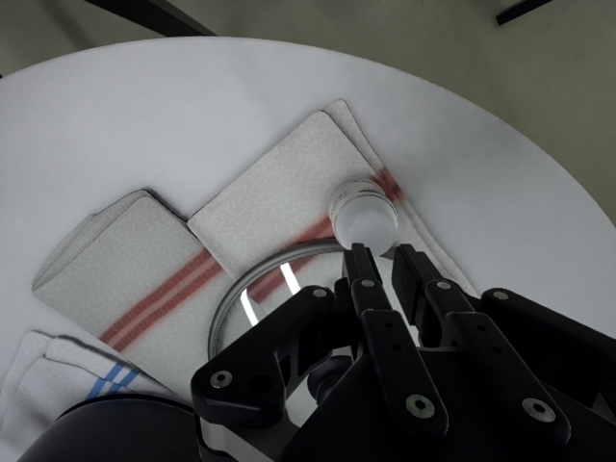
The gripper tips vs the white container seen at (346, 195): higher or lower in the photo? Lower
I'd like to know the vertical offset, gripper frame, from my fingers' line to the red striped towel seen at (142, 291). Down by 80 millimetres
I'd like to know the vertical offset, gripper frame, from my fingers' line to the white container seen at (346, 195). Up by 18 millimetres
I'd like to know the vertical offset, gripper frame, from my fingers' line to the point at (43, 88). Up by 87 millimetres
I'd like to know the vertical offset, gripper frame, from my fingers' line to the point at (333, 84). Up by 89 millimetres
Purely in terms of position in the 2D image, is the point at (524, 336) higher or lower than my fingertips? Lower
